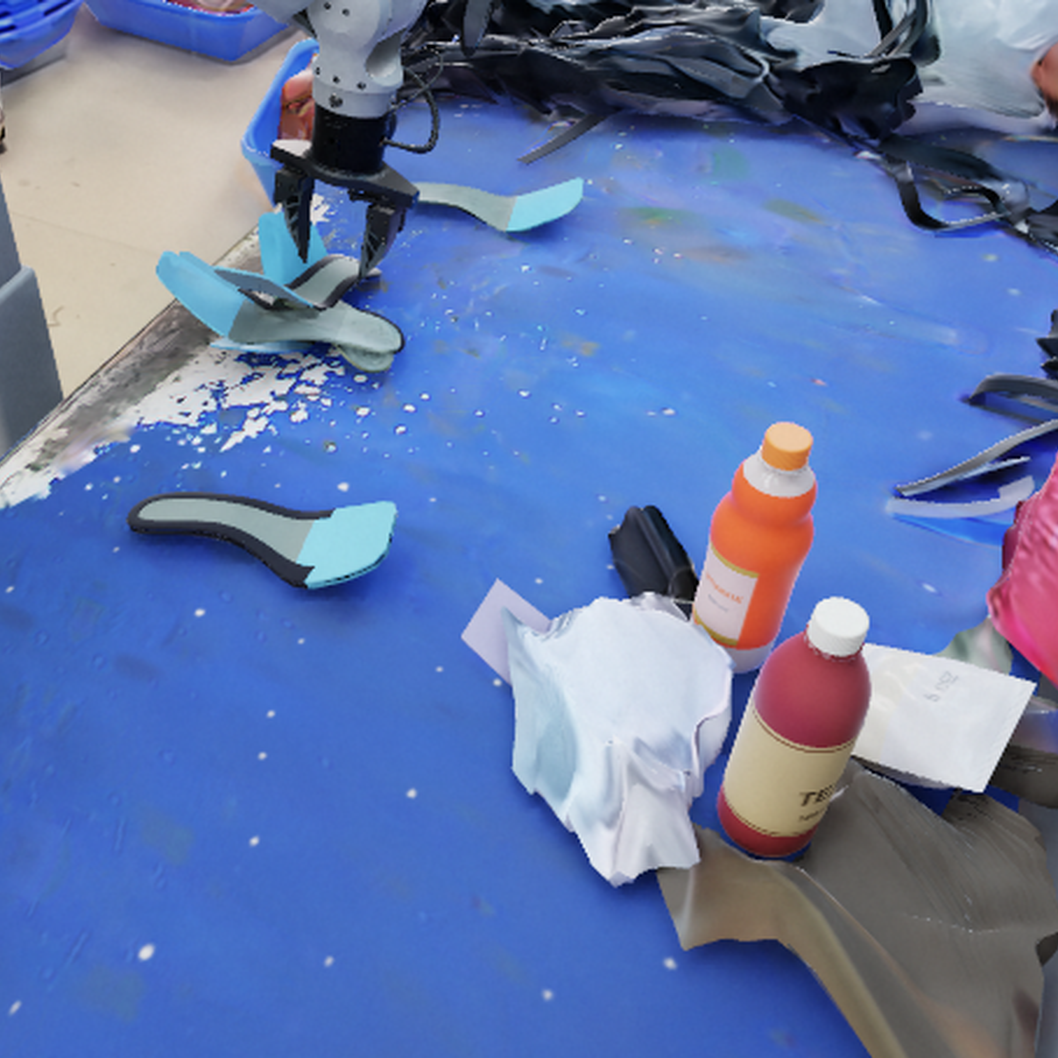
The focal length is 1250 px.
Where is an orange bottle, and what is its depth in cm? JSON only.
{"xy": [767, 499], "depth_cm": 81.7}
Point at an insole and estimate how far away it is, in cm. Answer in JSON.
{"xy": [334, 273], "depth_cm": 124.4}
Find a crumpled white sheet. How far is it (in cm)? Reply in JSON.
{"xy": [639, 674], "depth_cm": 90.1}
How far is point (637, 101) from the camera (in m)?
1.492
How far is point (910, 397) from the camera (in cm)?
117.4
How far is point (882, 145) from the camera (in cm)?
147.5
